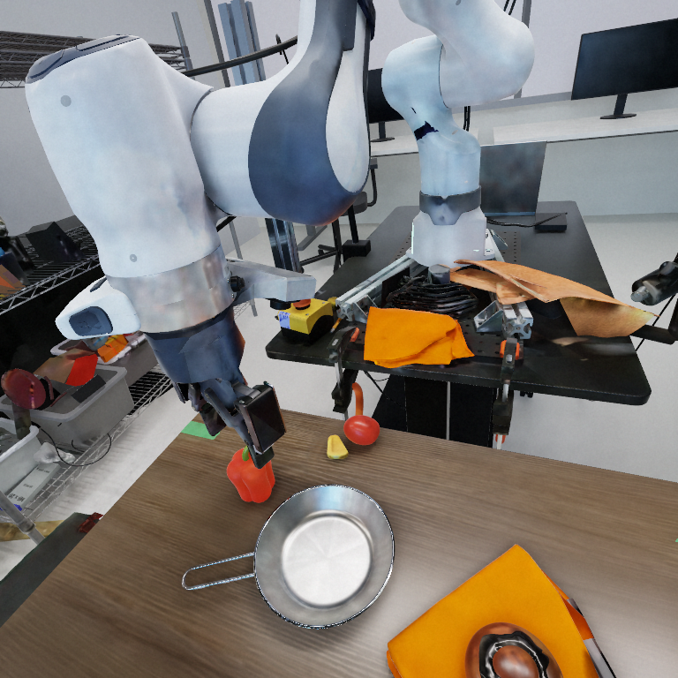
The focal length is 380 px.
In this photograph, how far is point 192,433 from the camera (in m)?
0.561

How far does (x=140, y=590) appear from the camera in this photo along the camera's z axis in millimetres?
382

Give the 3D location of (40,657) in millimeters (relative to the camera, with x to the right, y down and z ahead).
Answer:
(-268, 285, 344)

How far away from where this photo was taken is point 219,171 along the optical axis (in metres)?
0.277

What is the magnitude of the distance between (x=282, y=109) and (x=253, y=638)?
41.6cm

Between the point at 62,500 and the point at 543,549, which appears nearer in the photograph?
the point at 543,549

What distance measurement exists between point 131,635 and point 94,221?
14.24 inches

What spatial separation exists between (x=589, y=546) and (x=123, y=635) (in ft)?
1.445

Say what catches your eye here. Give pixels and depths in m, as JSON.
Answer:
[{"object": "light orange sheet", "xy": [605, 321], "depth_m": 0.600}, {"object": "orange folded cloth", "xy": [394, 339], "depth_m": 0.651}, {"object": "clamp", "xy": [342, 395], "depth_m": 0.670}, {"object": "black cable coil", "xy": [403, 290], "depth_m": 0.709}, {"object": "silver pan", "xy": [317, 585], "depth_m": 0.364}]

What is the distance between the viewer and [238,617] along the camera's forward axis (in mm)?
351

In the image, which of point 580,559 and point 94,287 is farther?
point 580,559

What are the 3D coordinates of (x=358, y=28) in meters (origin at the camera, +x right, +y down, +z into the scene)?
(0.014, -0.221, 0.274)

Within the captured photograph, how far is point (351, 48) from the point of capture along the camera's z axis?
263 millimetres

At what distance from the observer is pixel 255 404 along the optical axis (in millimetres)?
319

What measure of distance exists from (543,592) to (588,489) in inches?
5.54

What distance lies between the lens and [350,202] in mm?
285

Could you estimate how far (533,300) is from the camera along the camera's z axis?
665mm

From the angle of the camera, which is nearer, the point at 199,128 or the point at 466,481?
the point at 199,128
